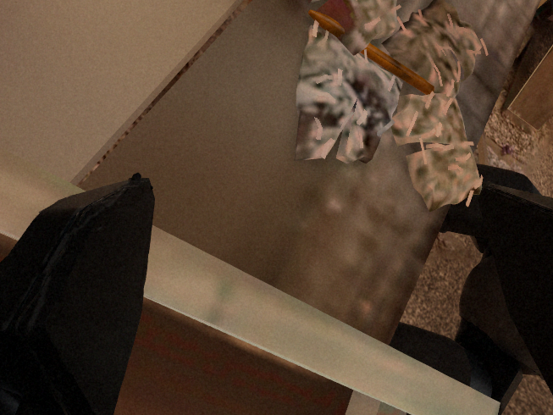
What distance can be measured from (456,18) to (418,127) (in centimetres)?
9.9

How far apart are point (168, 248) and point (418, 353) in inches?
15.63

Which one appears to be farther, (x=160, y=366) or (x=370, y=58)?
(x=370, y=58)

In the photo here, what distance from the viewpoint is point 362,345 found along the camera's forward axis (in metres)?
0.150

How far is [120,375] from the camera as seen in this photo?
7.9 centimetres

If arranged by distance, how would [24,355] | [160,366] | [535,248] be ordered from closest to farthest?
[24,355]
[535,248]
[160,366]

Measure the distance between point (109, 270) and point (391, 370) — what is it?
116mm

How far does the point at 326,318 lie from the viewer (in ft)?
0.478

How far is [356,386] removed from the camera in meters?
0.147

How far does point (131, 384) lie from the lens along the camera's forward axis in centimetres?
18.7

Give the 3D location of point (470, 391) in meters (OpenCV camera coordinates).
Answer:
(0.079, 0.075, 0.167)

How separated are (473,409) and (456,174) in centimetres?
15.6

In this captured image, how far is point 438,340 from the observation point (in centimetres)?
45.1

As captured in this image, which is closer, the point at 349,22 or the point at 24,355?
the point at 24,355

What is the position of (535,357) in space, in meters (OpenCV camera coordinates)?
(0.051, 0.029, 0.080)

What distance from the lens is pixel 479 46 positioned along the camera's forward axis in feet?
1.003

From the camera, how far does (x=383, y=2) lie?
0.272 meters
